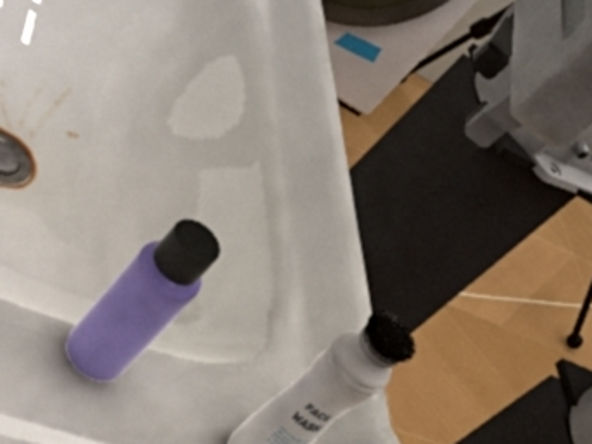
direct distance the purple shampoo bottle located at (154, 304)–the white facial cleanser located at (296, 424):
11.4cm
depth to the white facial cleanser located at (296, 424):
64.0cm
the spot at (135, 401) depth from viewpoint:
66.1cm
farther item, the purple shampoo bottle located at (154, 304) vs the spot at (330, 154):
the spot at (330, 154)
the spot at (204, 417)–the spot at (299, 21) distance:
49.3cm
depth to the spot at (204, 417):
68.8cm
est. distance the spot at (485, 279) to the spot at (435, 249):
136.6cm
